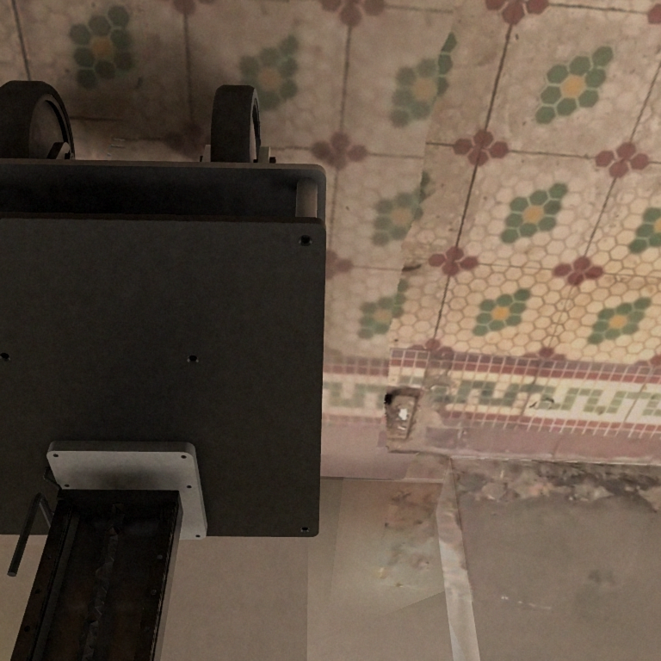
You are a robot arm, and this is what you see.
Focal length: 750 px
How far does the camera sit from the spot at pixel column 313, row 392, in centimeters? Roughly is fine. It's 83 cm away.
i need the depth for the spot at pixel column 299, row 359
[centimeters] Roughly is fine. That's 79 cm.
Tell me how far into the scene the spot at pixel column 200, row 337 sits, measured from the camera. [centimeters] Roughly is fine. 77 cm or so.
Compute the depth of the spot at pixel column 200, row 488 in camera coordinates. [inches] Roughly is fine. Roughly 37 in from the viewpoint.
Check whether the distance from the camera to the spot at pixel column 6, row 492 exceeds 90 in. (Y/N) N
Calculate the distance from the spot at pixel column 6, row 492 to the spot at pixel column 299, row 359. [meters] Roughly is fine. Somewhere around 0.45 m.
